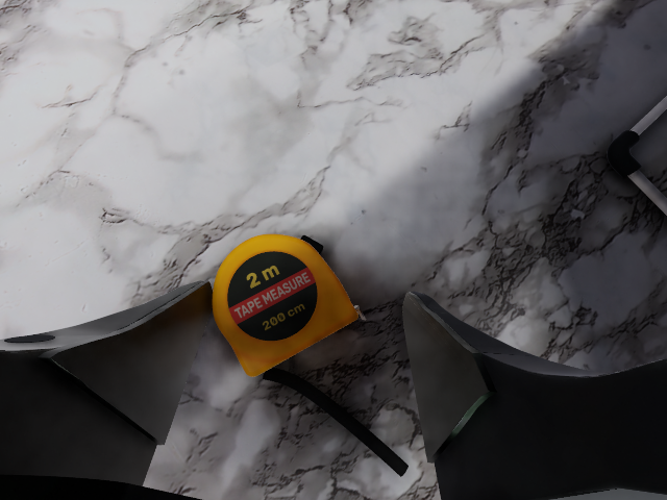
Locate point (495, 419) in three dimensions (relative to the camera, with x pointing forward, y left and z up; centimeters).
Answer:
(7.5, -3.9, -4.0)

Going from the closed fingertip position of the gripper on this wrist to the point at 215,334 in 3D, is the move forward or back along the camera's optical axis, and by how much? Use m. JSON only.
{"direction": "forward", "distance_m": 0.023}

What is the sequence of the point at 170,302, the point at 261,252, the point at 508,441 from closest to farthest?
the point at 508,441 < the point at 170,302 < the point at 261,252

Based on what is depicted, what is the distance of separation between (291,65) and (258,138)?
0.164 feet

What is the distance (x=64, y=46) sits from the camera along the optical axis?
18.4 cm

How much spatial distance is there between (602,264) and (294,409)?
18.9 centimetres

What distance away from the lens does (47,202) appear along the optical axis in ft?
0.56

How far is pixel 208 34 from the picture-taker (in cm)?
18.9

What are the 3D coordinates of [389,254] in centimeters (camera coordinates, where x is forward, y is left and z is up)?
(17.4, -3.0, -0.2)

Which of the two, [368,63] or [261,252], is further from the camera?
[368,63]

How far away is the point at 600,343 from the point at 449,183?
120 millimetres

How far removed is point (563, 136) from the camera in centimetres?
19.1

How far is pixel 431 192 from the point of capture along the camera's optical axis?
181 mm

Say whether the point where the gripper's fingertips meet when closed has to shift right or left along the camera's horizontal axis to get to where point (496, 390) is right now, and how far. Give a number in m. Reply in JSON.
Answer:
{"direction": "right", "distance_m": 0.049}

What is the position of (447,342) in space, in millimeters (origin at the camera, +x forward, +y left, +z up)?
(98, -35, -29)

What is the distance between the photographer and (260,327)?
0.14m

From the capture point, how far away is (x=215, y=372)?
0.16m

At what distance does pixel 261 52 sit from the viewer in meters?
0.19

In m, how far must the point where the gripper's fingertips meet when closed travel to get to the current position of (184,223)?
0.08

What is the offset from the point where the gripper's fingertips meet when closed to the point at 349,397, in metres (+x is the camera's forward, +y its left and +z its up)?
(0.021, -0.018, -0.059)

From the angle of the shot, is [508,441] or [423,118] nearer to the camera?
[508,441]

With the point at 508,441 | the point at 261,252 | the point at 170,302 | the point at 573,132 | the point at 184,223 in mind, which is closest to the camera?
the point at 508,441

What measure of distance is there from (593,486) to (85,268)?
0.670 ft

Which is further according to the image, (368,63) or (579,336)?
(368,63)

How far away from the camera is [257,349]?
14.2cm

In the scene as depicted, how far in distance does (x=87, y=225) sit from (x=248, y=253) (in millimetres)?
91

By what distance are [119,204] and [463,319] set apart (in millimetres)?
192
